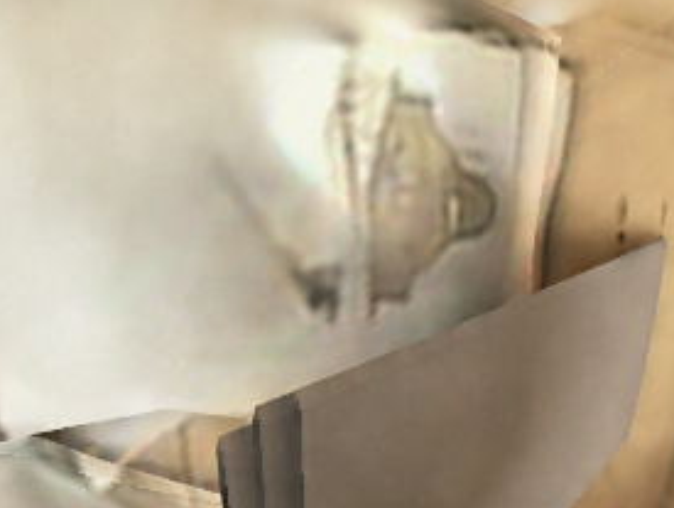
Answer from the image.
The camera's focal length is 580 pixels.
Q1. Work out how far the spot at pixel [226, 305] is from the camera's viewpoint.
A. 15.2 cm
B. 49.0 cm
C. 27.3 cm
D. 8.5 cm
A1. A

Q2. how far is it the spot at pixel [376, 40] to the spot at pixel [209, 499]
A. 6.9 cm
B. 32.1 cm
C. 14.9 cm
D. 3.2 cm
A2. C

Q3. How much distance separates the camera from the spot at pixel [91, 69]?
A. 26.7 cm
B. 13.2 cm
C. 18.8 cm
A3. B

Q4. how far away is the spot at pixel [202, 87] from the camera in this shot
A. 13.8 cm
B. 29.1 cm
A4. A

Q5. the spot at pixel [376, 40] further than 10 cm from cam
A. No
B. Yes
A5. B

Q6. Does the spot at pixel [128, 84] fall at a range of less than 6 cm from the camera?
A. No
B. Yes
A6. A

